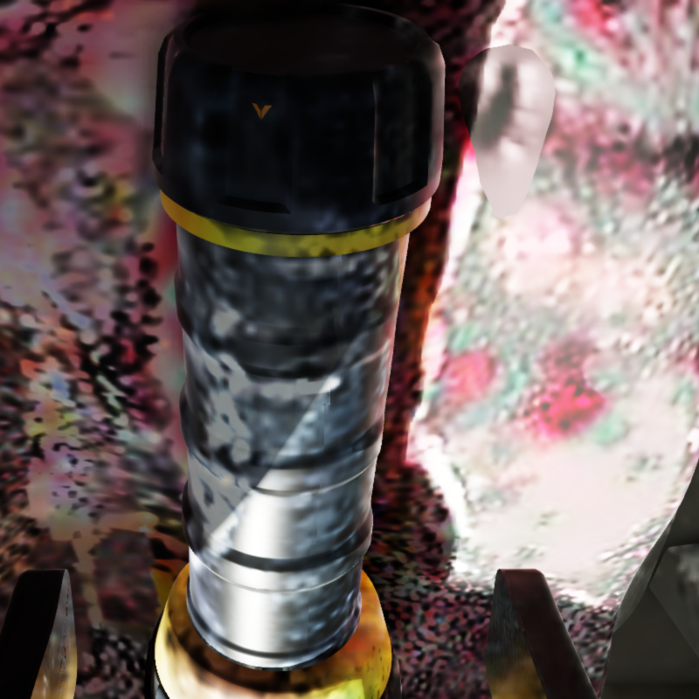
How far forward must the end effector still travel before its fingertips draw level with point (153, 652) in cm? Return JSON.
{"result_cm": 6.8}

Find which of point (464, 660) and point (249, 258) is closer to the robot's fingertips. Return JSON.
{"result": "point (249, 258)"}

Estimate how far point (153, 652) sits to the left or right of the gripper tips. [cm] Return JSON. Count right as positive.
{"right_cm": -2.9}

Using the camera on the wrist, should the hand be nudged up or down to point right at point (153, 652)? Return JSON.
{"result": "down"}

